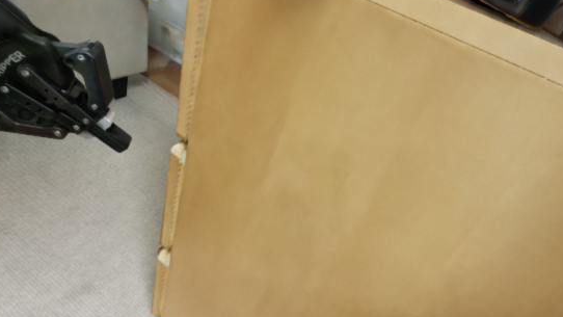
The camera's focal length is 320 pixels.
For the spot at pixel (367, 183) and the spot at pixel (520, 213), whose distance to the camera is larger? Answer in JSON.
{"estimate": "spot at pixel (367, 183)"}
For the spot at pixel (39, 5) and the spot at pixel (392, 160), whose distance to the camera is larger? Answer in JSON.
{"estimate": "spot at pixel (39, 5)"}
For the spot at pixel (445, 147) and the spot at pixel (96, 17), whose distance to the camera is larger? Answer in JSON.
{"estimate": "spot at pixel (96, 17)"}
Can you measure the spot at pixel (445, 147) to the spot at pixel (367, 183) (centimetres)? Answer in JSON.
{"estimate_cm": 8.2}
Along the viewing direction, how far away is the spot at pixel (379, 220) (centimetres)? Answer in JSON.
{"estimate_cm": 31.7}
